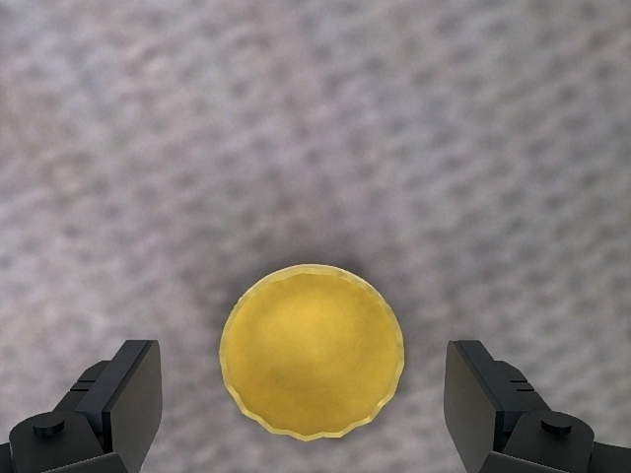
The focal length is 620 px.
Judging by depth only, is pixel (362, 253) nearer to the viewer than pixel (472, 389)? Reply YES or NO.
=> NO
Tell me the distance from the camera to the yellow disc at (311, 319). Use mm. Leave out the unit.
=> 173
Does pixel (112, 163) fall at a range of less than 300 millimeters from the camera? Reply YES or NO.
=> YES
Is pixel (186, 443) less than 100 millimeters away from where the picture was taken? Reply YES or NO.
=> NO
For the log: distance between pixel (362, 253) and the yellow disc at (311, 319), in mm? Leave out the unit.
=> 23
What's the camera's distance to pixel (377, 2), in mm? Leave out the unit.
=> 158
Depth of pixel (150, 170) from the viewer, in mm? Leave out the unit.
=> 167
How far is pixel (531, 97) from me, looking through this camera, in mm? Leave out the unit.
=> 164
